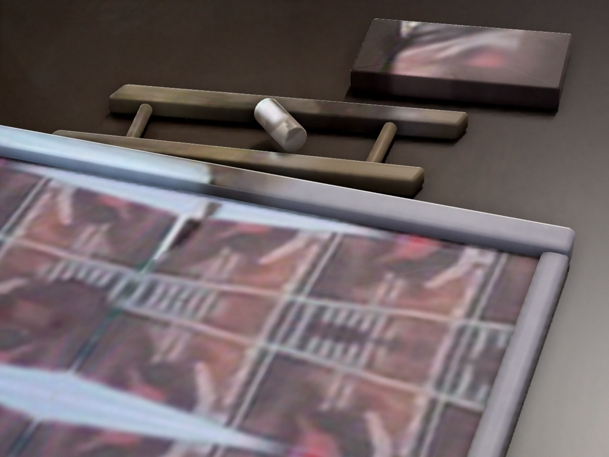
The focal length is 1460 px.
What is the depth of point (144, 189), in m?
0.696
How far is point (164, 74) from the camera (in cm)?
80.2
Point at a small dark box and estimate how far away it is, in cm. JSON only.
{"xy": [404, 66], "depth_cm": 77.1}
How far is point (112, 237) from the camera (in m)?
0.666
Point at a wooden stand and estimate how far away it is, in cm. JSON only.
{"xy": [448, 126], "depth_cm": 73.5}
